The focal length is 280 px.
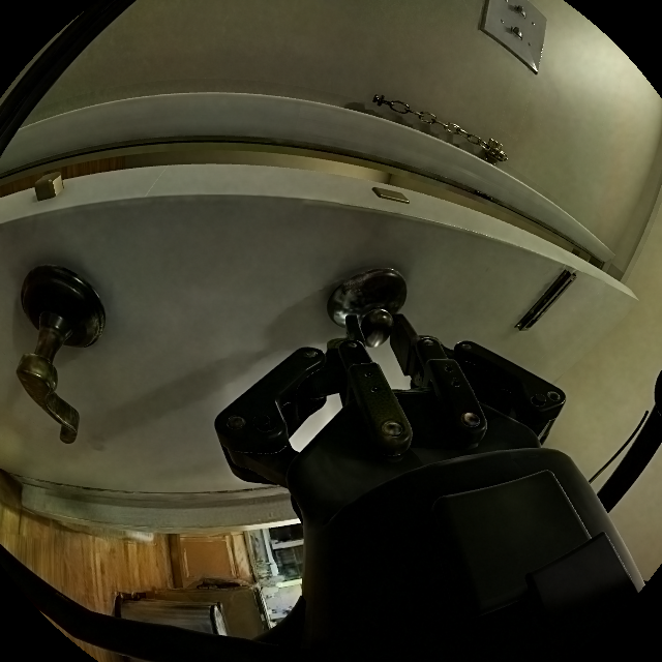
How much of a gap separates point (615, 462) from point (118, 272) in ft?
5.268

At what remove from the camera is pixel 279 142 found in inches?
9.14

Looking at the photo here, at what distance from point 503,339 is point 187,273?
0.342 m

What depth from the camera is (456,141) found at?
0.877 feet

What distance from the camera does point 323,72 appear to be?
7.50 inches

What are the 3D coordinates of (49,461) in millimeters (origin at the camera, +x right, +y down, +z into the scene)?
(-629, 292, 340)

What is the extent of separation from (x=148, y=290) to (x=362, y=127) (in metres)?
0.246

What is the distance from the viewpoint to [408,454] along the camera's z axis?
71 millimetres

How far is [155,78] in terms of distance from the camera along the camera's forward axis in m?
0.146

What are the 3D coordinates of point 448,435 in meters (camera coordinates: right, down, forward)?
(0.036, 0.032, 0.076)

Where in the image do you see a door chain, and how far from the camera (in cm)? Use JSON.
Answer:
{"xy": [459, 129], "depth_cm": 24.4}

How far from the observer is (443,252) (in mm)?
165

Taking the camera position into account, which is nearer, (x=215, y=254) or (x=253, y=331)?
(x=215, y=254)

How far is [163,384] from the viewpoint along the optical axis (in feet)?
0.677

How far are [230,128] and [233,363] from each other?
0.705ft

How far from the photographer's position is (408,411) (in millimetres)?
89

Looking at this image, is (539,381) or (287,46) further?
(287,46)

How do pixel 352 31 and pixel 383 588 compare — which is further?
pixel 352 31
